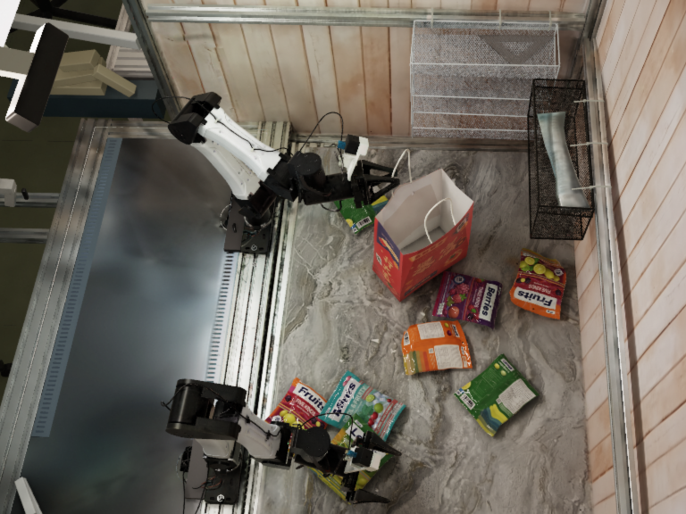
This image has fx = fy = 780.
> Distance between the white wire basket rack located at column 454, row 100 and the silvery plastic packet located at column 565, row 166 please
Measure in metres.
0.40 m
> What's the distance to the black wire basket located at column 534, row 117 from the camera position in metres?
1.65 m
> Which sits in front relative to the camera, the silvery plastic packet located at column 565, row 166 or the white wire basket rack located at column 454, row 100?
the silvery plastic packet
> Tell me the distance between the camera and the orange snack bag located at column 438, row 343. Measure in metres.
1.80 m
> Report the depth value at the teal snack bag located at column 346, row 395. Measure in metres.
1.75 m
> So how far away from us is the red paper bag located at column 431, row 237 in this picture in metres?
1.96 m
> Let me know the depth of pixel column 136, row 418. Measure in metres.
1.81 m
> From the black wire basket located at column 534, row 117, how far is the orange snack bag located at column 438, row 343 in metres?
0.55 m
